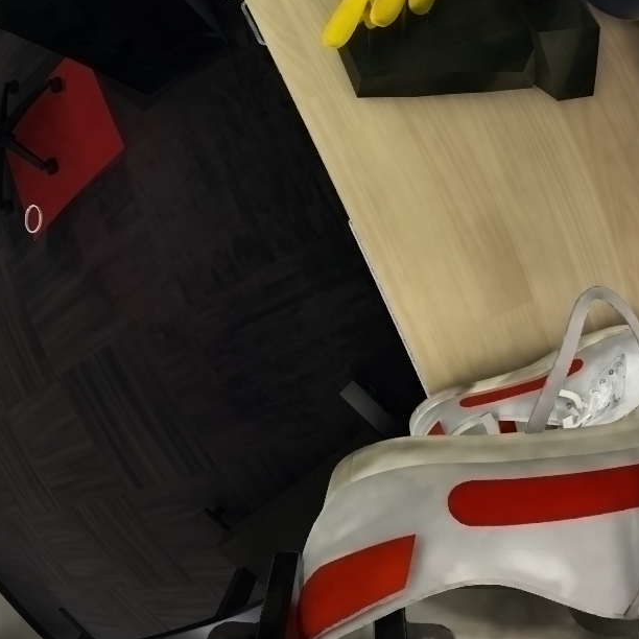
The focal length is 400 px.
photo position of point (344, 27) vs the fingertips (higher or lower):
higher
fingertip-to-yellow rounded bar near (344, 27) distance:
23.2 cm
